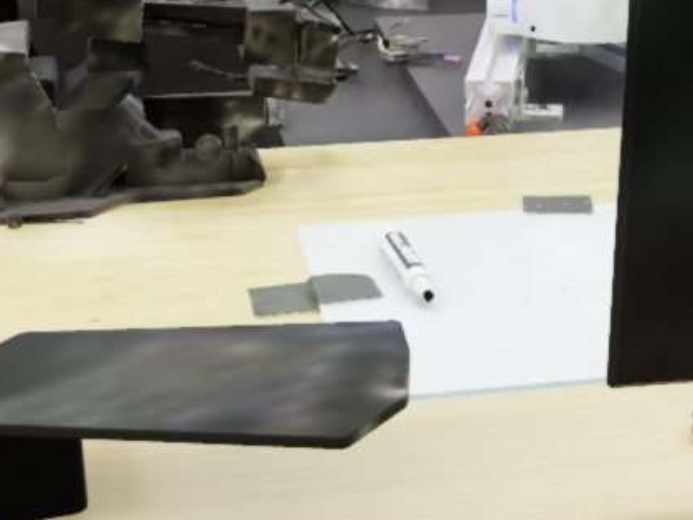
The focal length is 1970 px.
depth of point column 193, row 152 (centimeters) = 143.1
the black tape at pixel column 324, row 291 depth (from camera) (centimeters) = 121.6
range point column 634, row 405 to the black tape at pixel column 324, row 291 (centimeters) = 24.5
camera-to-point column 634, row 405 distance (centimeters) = 104.8
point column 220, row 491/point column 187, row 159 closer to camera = point column 220, row 491
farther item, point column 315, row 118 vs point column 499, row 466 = point column 315, row 118
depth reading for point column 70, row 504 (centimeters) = 95.6
